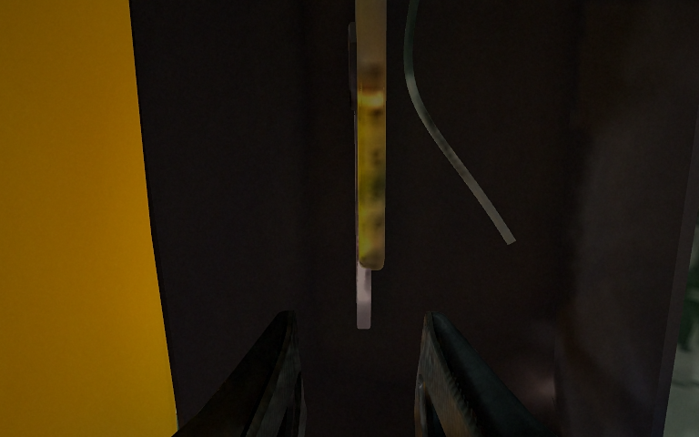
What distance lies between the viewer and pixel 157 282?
0.168 metres

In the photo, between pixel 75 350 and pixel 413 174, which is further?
pixel 413 174

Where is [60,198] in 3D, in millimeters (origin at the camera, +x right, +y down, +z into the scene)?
(-74, -5, 112)

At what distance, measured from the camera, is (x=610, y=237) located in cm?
15.0

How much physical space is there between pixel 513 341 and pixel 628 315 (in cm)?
10.8

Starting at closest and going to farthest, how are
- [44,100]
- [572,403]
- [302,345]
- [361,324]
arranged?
[44,100] → [572,403] → [361,324] → [302,345]

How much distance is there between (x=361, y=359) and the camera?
268 mm

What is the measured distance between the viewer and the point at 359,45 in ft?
0.644

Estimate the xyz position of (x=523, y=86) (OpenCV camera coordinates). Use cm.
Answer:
(8.4, -6.3, 21.0)

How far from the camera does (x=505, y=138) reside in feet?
0.711

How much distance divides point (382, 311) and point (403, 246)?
42 mm

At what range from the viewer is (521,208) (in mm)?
220

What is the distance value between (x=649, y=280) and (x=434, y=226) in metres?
0.123

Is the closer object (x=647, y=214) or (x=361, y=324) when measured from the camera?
(x=647, y=214)

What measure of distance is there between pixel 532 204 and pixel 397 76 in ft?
0.312

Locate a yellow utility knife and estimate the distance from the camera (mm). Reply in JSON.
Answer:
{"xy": [369, 240], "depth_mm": 218}

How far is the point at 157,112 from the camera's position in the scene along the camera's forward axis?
0.523ft

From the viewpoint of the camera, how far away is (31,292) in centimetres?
10.2
